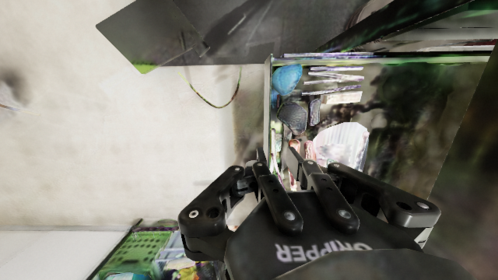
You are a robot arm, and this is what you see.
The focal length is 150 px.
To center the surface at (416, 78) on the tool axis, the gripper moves 23 cm right and 8 cm up.
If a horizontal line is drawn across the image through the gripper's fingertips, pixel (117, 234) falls below it.
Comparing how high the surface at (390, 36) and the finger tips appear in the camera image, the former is higher.
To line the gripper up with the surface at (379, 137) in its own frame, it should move 20 cm right and 1 cm down.
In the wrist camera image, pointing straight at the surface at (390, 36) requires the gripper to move up.
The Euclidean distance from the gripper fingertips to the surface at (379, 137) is 22 cm.
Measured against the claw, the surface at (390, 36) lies right.
